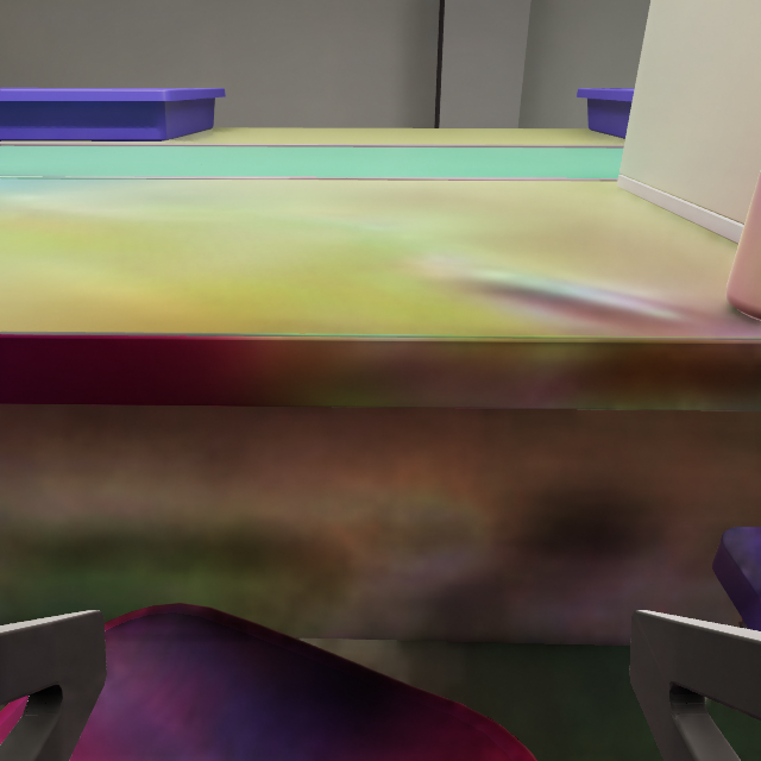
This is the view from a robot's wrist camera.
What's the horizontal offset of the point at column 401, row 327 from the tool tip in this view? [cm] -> Right 1.1 cm.
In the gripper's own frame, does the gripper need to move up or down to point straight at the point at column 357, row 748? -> Down.
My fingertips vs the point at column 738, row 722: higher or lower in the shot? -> Higher.
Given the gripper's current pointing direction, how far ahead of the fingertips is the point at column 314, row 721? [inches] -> Around 8.5 in.
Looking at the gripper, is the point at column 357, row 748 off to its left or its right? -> Left.
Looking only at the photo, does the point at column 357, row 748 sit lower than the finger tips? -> Yes.
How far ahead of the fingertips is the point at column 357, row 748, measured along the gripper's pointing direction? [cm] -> Around 20.2 cm.
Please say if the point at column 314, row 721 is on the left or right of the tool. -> Left.
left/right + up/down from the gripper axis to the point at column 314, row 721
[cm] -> Left 3.7 cm, then down 17.3 cm.
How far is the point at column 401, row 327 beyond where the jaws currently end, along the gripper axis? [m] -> Around 0.145 m.
